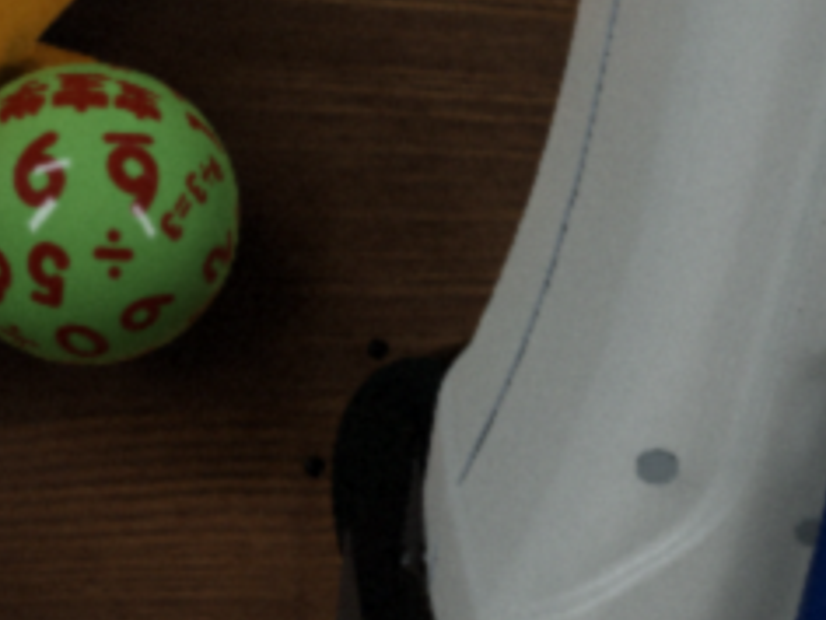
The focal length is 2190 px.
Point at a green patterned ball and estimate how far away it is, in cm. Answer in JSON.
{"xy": [124, 236], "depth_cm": 45.2}
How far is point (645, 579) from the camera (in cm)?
22.6
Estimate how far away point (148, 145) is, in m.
0.457
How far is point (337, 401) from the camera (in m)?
0.524
